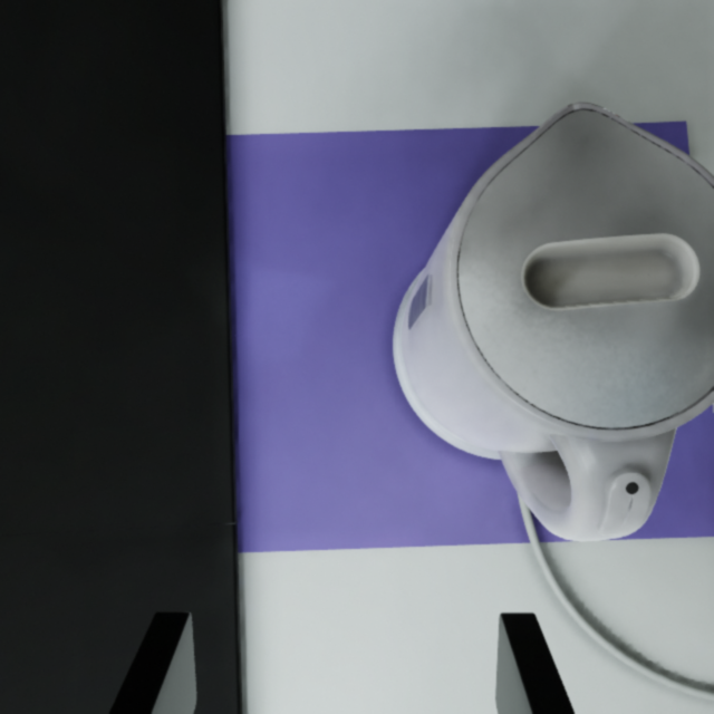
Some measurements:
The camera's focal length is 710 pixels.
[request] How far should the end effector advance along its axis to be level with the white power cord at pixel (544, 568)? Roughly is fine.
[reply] about 25cm
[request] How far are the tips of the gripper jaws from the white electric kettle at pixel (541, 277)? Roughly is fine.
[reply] about 17cm
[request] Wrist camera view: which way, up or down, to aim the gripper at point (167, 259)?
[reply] up
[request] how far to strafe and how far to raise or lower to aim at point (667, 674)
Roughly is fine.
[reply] right by 19cm, then down by 19cm
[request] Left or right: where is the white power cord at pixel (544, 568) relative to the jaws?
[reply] right
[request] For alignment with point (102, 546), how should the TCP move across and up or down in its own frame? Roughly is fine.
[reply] left by 15cm, then down by 11cm
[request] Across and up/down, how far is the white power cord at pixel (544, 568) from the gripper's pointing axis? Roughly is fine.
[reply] right by 11cm, then down by 13cm
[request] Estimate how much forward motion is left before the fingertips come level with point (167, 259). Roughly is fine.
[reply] about 31cm
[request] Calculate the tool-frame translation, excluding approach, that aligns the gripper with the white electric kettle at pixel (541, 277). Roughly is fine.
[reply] right by 7cm, then up by 6cm
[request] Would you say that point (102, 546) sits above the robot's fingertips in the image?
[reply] yes
